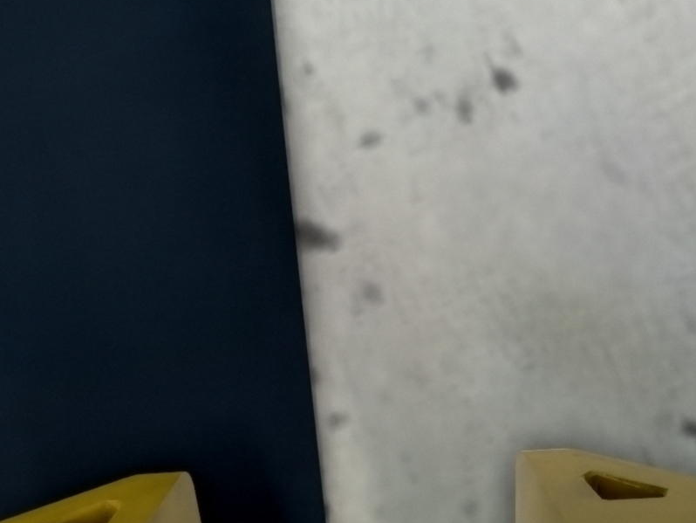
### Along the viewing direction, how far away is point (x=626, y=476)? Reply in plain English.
Measured from the camera, point (x=626, y=476) is 79 millimeters away.

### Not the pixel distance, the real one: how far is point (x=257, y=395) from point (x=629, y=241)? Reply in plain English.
Going straight from point (x=257, y=395) to point (x=629, y=241) covers 46 millimeters.

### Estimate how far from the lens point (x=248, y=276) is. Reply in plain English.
In camera coordinates, point (x=248, y=276) has a depth of 111 millimeters.

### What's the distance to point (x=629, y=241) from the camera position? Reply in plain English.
The range from the camera to point (x=629, y=241) is 112 millimeters.

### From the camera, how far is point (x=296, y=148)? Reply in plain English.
The distance from the camera to point (x=296, y=148) is 113 millimeters.

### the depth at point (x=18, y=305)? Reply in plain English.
In this image, the depth of point (x=18, y=305) is roughly 111 millimeters.

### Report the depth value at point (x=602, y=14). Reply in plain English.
The estimated depth of point (x=602, y=14) from the camera is 113 millimeters.

